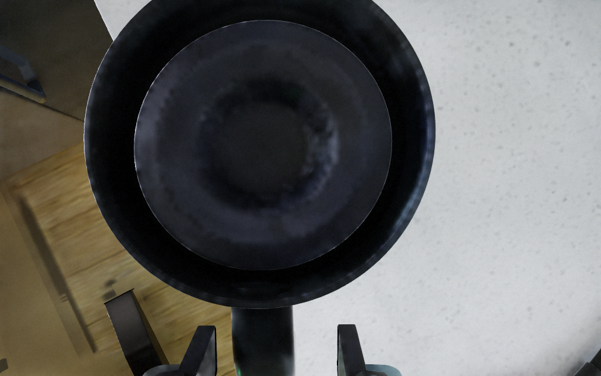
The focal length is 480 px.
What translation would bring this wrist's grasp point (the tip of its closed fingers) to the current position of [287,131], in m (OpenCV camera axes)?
(0.004, -0.088, 0.000)

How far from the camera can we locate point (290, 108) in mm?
195

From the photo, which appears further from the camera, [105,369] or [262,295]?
[105,369]

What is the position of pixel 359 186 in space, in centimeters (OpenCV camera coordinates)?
(2.2, -0.1, 17.9)

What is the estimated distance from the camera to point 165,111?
182 mm

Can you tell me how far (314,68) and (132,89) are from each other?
0.260 feet

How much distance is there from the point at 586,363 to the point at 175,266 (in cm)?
30.7

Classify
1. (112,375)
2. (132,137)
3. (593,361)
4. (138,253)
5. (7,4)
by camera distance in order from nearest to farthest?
(138,253)
(132,137)
(593,361)
(7,4)
(112,375)

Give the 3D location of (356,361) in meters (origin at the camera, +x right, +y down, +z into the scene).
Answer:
(0.019, 0.059, 0.162)

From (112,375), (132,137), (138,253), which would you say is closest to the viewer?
(138,253)

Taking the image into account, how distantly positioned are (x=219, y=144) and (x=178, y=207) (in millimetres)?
33

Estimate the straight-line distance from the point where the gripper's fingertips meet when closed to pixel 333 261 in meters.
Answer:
0.041

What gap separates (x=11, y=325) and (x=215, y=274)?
4.330 feet

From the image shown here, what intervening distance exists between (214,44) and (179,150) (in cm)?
4.3

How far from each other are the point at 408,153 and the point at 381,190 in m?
0.027

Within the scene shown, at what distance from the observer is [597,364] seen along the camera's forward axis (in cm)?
33.3

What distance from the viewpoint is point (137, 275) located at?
49.49 inches

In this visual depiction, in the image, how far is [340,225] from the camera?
7.06 inches

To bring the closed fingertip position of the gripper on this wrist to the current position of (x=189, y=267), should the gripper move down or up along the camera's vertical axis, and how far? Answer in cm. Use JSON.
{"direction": "up", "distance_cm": 3.2}

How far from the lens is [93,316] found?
125.3 centimetres

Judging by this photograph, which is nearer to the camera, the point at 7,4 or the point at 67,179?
the point at 7,4

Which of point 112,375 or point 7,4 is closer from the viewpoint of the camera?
point 7,4

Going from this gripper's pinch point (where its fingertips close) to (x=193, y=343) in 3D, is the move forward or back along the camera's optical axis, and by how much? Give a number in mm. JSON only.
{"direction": "back", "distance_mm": 21}

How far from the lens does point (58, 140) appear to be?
107.0 cm

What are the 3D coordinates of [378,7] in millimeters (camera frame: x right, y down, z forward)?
(30, -69, 181)

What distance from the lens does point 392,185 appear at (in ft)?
0.670

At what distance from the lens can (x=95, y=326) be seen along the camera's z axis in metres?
1.252
